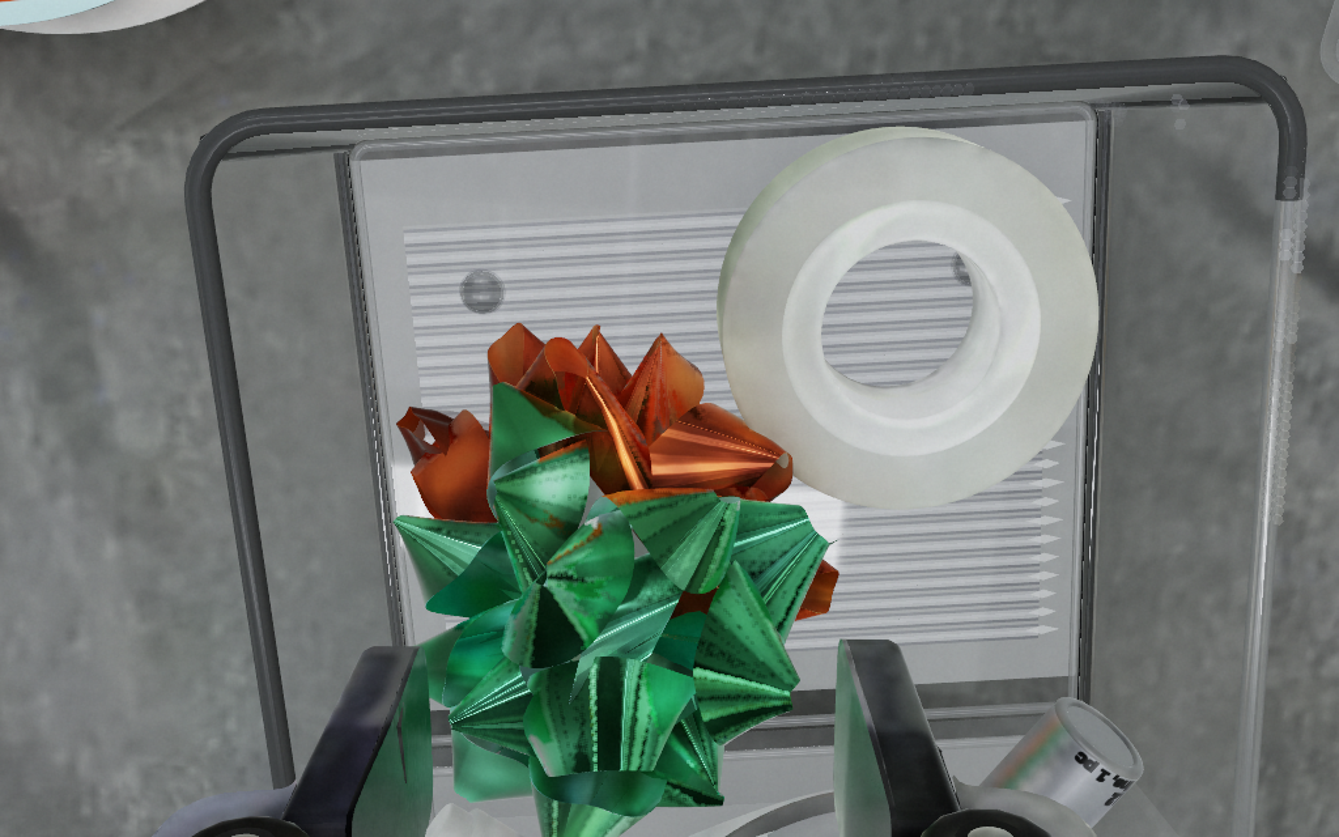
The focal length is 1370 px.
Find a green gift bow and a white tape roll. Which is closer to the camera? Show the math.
Green gift bow: at (667, 692), depth ≈ 17.7 cm
White tape roll: at (857, 441), depth ≈ 19.9 cm
Compare the depths: 17.7 < 19.9
Closer to the camera: green gift bow
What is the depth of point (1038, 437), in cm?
20.0
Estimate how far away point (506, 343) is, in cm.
20.8
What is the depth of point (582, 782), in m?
0.191
